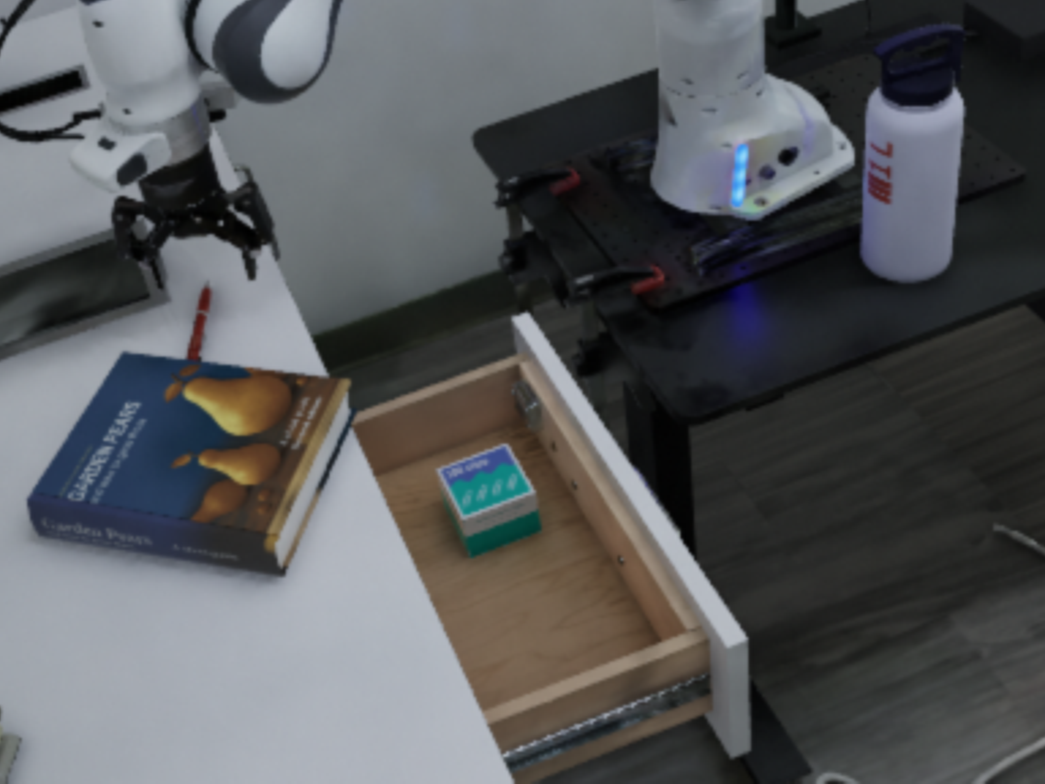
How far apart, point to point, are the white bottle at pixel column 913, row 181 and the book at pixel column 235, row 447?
0.71 m
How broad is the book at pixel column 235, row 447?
0.24 m
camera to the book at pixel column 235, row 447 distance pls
1.25 m
